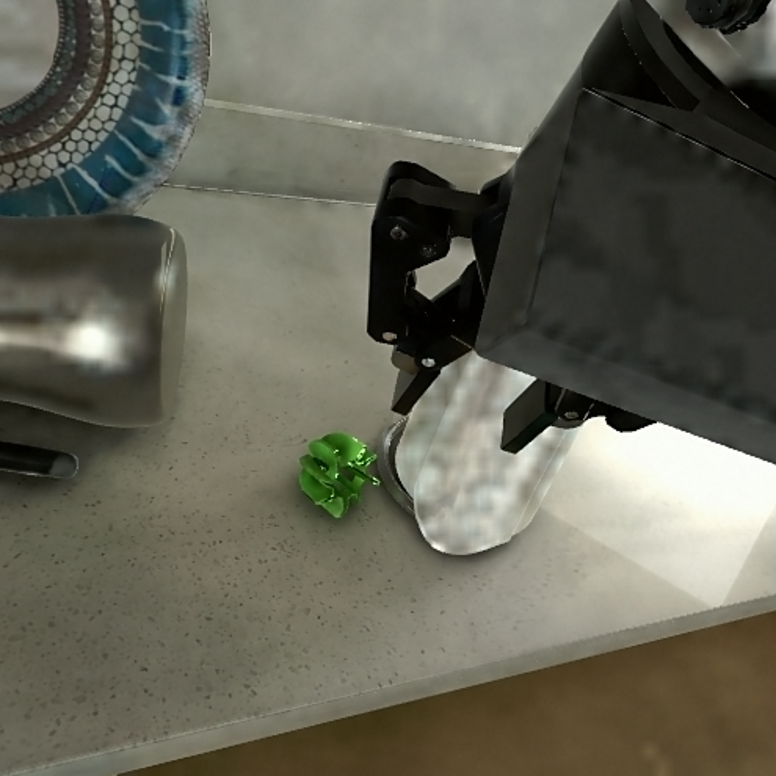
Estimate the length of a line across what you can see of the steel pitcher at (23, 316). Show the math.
Physical size ≈ 17.0 cm
Edge pixels: (11, 471), (31, 218)
Size in the image = √((31 - 11)² + (471 - 218)²) = 254 px
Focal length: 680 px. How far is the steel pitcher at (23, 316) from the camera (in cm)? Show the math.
Depth = focal length · physical size / size in the image = 680 · 17.0 / 254 = 45.5 cm
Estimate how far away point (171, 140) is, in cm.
65.7
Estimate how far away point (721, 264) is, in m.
0.096
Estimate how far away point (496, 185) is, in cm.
20.0
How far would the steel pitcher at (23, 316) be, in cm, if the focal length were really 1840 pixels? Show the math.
Depth = focal length · physical size / size in the image = 1840 · 17.0 / 254 = 123.1 cm
